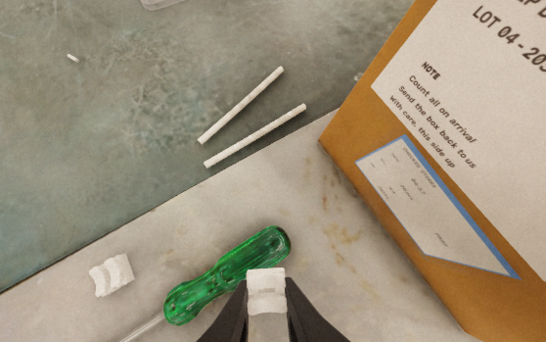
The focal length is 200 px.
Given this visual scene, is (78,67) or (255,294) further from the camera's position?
(78,67)

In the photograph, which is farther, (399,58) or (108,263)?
(108,263)

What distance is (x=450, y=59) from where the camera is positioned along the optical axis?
2.67 inches

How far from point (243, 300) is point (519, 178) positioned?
0.105m

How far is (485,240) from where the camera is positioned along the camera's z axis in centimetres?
9.0

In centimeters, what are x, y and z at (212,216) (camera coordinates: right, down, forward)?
(-4.7, 3.4, 15.4)

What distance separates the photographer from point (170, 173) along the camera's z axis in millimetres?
164

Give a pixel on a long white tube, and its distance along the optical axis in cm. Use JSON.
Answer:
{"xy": [227, 118], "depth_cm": 17.5}

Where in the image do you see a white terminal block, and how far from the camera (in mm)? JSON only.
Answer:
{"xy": [271, 283], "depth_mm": 96}

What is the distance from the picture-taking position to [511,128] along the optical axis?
0.064 m

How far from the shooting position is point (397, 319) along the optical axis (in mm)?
139

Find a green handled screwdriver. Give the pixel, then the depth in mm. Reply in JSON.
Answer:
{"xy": [279, 243], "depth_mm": 130}

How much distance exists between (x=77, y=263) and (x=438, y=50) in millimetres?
236

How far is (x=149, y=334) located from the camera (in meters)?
0.131

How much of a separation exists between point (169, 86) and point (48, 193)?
0.133m

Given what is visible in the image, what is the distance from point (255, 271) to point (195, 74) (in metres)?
0.187

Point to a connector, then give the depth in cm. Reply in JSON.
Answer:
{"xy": [113, 269], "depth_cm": 13.0}

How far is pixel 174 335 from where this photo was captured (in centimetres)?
13.1

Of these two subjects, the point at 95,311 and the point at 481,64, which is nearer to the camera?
the point at 481,64

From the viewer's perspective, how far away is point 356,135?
12.7 centimetres

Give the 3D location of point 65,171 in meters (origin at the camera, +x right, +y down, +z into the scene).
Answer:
(-0.174, 0.000, 0.161)
